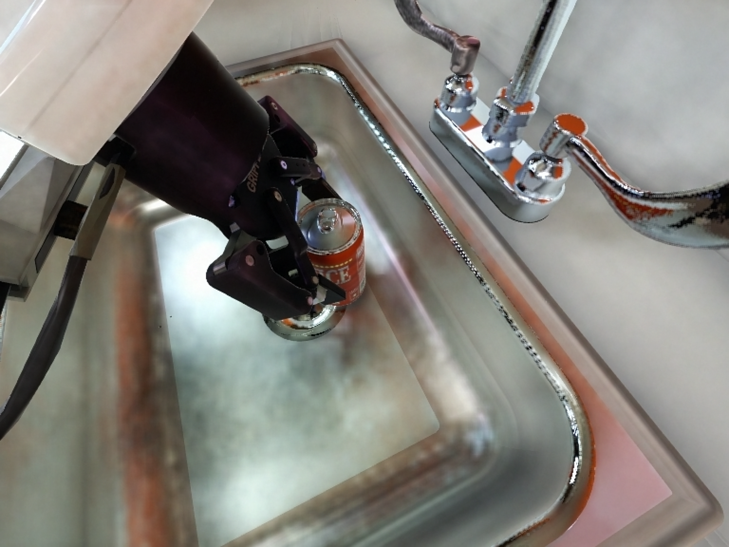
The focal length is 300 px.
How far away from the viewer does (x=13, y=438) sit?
17.8 cm

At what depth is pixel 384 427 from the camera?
259 millimetres

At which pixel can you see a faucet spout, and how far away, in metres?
[549, 37], 0.169 metres

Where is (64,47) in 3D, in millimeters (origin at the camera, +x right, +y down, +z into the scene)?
(-62, -47, 63)

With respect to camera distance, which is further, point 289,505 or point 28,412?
point 289,505

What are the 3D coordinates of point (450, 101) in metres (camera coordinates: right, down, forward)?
(0.069, -0.139, 0.245)

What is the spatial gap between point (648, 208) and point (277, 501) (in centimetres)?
30.3

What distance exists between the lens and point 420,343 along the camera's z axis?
11.32 inches

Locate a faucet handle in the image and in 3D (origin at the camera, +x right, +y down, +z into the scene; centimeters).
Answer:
(564,135), at (11.1, -7.7, 16.9)

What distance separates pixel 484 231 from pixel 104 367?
13.01 inches

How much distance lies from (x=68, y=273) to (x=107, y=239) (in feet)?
0.966

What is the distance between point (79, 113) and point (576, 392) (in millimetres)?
229

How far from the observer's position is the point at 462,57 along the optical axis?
0.218 m

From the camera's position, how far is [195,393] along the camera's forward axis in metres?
0.275

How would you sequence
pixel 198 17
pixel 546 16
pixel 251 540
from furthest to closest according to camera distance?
pixel 251 540 → pixel 546 16 → pixel 198 17

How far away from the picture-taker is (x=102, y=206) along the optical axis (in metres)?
0.111

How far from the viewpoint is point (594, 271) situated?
20.3cm

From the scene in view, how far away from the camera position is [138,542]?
21.5 centimetres
